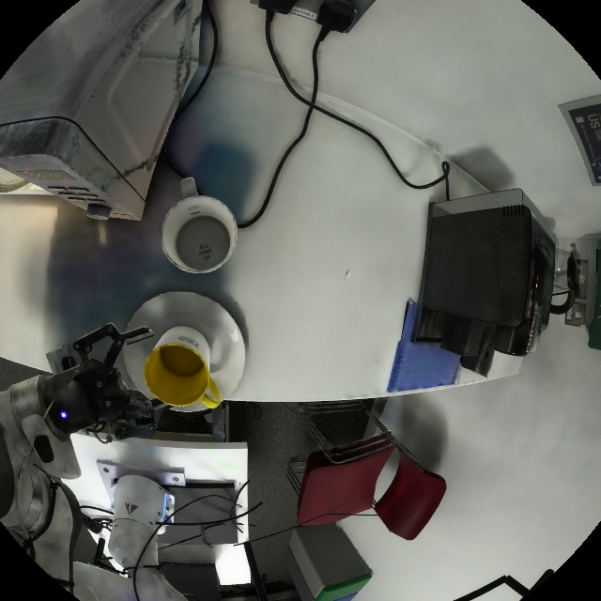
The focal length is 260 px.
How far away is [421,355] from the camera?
0.523 metres

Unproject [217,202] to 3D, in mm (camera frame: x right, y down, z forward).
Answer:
(-92, -109, 261)

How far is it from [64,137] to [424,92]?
501 mm

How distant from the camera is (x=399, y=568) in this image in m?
0.926

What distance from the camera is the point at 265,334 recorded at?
40.1 cm

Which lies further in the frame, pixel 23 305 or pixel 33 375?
pixel 33 375

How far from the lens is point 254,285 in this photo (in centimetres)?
38.7

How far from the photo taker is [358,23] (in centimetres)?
19.5

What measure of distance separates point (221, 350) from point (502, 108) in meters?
0.646

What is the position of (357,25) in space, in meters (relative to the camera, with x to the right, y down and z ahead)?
(0.079, -0.380, 0.201)

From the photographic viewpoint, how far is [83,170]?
0.122 metres

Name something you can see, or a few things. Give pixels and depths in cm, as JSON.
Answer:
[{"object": "mug", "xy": [193, 240], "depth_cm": 34.2}, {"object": "coffee machine power cord", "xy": [425, 187], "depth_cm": 40.3}, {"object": "black power cable", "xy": [180, 113], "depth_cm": 30.3}]

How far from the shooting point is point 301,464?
1513 millimetres

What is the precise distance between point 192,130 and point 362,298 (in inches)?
16.26

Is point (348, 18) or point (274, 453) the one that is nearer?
point (348, 18)

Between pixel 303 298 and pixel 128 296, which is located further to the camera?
pixel 303 298

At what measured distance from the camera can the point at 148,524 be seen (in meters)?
0.340

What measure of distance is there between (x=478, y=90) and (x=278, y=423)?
5.425 feet
